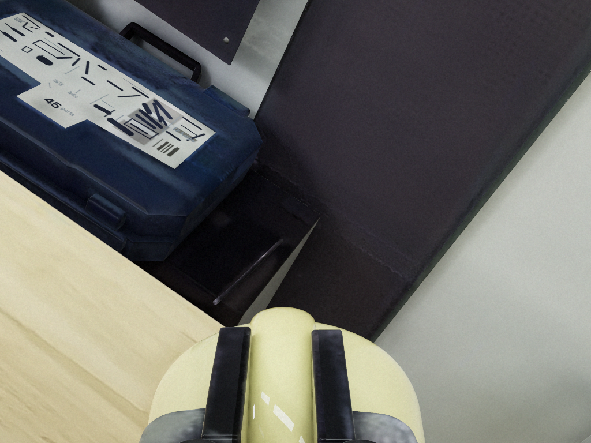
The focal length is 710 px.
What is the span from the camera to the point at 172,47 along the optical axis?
0.958 metres

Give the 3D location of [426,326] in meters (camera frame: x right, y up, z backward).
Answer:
(0.193, -0.155, -1.048)

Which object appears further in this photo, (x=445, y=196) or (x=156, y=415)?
(x=445, y=196)

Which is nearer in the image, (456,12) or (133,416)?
(133,416)

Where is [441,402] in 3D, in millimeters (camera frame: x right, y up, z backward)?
(229, -284, -1110)

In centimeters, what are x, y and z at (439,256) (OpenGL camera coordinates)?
(19.5, -4.7, -95.7)

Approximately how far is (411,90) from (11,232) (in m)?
0.588

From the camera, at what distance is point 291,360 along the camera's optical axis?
152mm

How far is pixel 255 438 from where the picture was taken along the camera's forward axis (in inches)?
5.63

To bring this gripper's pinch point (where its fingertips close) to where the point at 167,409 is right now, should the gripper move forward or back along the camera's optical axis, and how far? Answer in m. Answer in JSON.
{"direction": "forward", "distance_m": 0.037}

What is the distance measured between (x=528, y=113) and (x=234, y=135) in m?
0.351

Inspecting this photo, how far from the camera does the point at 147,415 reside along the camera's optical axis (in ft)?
1.089

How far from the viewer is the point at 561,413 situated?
40.36 inches

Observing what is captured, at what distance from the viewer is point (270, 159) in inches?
39.18

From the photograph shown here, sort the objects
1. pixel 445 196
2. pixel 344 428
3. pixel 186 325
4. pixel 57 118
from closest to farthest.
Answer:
pixel 344 428
pixel 186 325
pixel 57 118
pixel 445 196

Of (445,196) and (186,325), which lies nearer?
(186,325)

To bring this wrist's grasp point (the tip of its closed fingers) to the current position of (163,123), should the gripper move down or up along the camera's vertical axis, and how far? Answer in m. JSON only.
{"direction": "up", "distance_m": 0.150}

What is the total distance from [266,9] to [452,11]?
0.234 meters

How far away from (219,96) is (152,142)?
6.38 inches

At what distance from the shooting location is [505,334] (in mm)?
997

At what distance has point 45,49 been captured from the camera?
2.795ft

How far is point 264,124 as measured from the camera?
971mm

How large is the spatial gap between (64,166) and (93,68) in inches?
6.81

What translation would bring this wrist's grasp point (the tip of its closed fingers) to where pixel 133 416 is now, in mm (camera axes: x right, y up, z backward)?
(-72, -58, -164)

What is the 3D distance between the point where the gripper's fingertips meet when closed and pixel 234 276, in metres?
0.669

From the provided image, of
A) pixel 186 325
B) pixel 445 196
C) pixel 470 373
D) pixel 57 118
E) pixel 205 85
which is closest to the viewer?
pixel 186 325

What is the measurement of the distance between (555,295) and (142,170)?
0.556m
